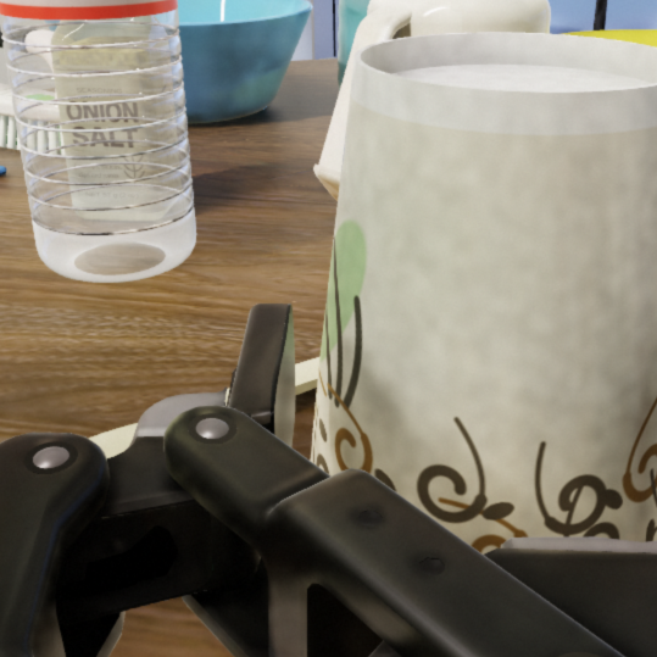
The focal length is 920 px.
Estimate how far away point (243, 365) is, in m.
0.133
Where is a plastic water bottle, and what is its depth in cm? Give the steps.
Position in the image: (123, 144)
Edge pixels: (9, 83), (182, 68)
Size in pixels = √((182 − 9)² + (83 − 68)²) = 174 px
True size ≈ 6.1 cm
Distance from the camera = focal length × true size ÷ size in pixels = 920 × 6.1 ÷ 174 = 32.3 cm
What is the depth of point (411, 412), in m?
0.154
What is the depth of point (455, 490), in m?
0.155
